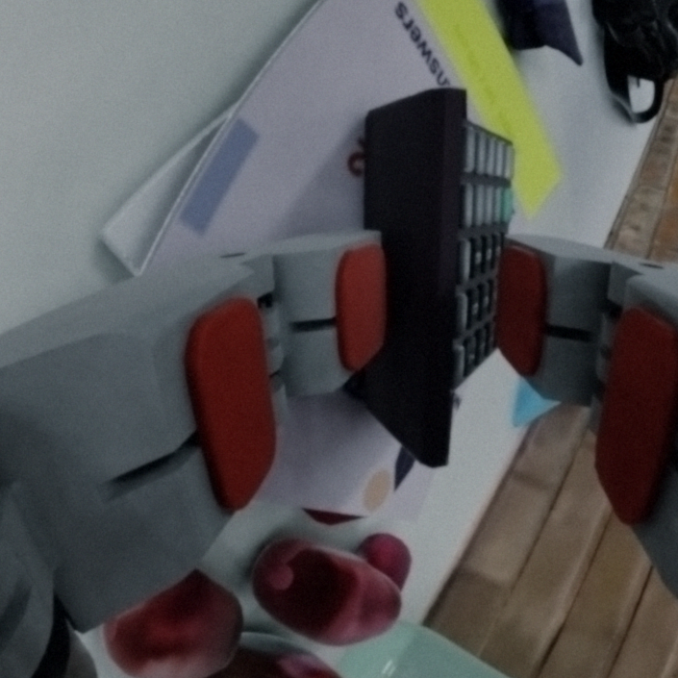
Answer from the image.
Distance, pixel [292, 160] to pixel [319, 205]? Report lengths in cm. roughly 1.9 centimetres
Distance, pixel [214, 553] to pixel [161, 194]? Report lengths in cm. roughly 14.8 centimetres
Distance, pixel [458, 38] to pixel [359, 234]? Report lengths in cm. roughly 12.6 centimetres
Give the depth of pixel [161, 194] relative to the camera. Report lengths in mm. It's 140 millimetres away.
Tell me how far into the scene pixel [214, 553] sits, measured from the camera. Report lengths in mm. Approximately 194 millimetres.
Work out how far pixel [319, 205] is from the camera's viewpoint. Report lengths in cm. That's 15.2 centimetres.
